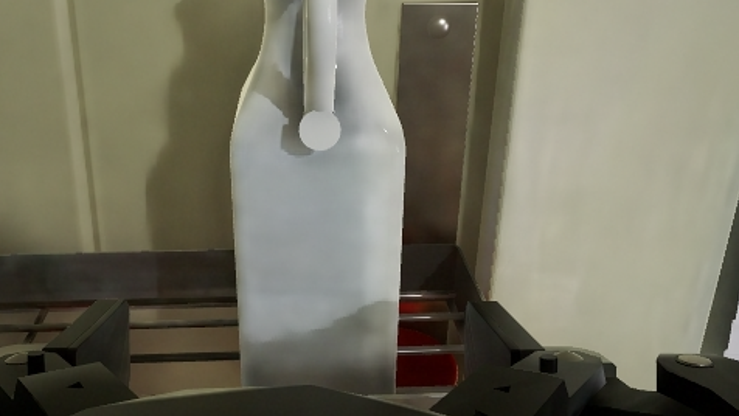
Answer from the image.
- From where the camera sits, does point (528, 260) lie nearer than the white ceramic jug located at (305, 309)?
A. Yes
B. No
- B.
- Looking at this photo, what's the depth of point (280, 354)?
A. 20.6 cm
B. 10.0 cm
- A.
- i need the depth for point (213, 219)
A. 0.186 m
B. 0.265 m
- B.
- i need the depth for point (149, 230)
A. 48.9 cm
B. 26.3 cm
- B.
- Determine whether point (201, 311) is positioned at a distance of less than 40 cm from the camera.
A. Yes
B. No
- A.
